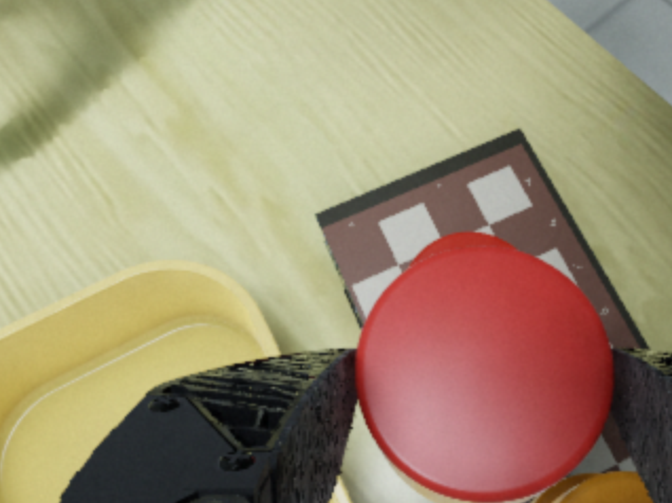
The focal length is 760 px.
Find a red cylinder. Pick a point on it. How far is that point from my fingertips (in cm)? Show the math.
Where the fingertips would meet: at (480, 365), depth ≈ 17.5 cm
Red cylinder: at (455, 339), depth ≈ 16.1 cm
Ahead = object depth - fingertip depth = 16.1 - 17.5 = -1.4 cm
Right of the fingertips ≈ -0.6 cm
Down from the fingertips ≈ -0.8 cm
Distance = sqrt(ahead^2 + right^2 + down^2) = sqrt((-1.4)^2 + (-0.6)^2 + (-0.8)^2) = 1.7 cm
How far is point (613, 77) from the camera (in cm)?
47.3
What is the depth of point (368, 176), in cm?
44.4
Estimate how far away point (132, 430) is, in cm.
10.8
